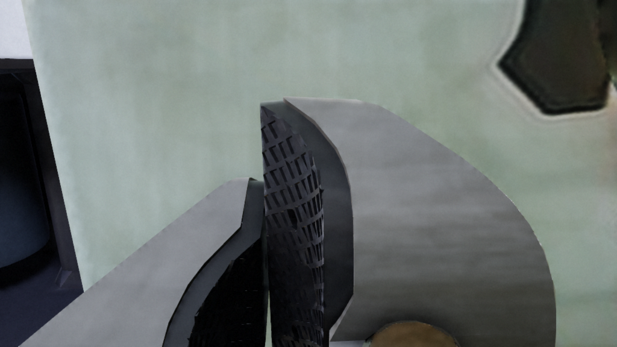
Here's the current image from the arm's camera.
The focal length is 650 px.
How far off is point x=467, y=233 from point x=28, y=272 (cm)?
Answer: roughly 82.6 cm
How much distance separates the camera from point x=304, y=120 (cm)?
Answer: roughly 6.5 cm
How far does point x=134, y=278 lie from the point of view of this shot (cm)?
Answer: roughly 7.2 cm
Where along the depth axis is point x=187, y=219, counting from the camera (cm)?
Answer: roughly 8.1 cm
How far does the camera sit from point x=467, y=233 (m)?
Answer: roughly 0.054 m
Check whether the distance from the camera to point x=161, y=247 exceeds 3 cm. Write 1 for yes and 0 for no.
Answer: 1
